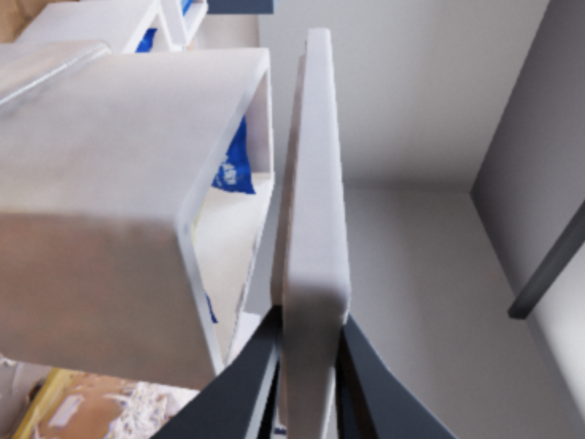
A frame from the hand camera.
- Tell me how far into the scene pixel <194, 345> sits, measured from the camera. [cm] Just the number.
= 18.6
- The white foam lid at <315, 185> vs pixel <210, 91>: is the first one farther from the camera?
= No
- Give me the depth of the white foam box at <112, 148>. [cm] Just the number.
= 18.6
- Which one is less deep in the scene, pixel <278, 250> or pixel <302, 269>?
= pixel <302, 269>
